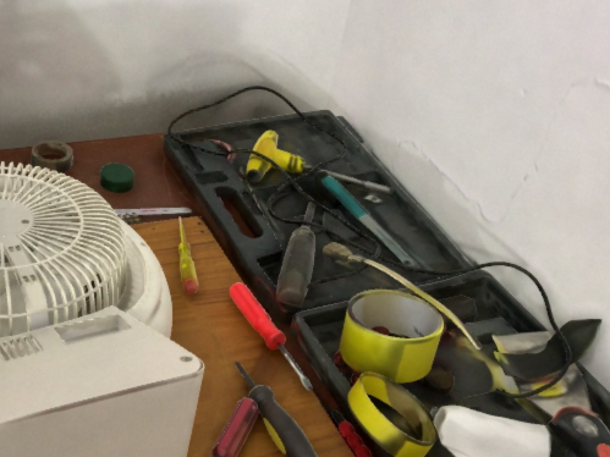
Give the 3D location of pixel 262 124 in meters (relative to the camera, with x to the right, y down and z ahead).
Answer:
(-0.054, -0.132, 1.156)

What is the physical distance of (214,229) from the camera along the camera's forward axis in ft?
3.26

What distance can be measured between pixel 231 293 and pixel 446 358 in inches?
8.45

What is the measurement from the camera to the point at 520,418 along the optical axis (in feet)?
2.69

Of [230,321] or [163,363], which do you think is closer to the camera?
[163,363]

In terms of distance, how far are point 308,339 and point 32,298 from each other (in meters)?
0.29

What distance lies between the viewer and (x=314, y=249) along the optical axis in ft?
3.15

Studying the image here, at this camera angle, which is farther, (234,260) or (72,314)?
(234,260)

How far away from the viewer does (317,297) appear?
92.6cm

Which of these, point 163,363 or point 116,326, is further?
point 116,326

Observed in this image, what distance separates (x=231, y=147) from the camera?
1.11 meters

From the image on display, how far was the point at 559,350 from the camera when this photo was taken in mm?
877

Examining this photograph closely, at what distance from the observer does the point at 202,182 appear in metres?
1.04

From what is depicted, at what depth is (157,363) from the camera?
631 millimetres

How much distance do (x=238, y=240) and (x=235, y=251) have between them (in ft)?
0.04

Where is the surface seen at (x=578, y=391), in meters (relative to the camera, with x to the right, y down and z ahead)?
(0.243, 0.146, 0.850)

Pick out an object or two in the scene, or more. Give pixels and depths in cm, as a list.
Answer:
- white crumpled sheet (494, 447): 78.1 cm
- scraper (570, 419): 80.8 cm
- narrow yellow tape roll (363, 418): 75.1 cm
- large yellow tape roll (407, 317): 88.5 cm
- red screwdriver (232, 435): 72.6 cm
- white appliance (48, 402): 57.6 cm

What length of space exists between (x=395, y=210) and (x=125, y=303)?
431 mm
